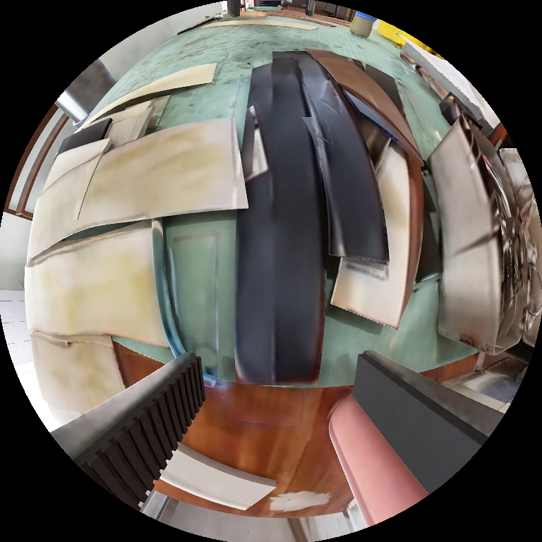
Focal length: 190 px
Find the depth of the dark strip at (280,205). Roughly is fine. Maybe 4 in.
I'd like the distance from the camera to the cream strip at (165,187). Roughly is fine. Around 4 in.
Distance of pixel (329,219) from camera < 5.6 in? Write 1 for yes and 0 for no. 1
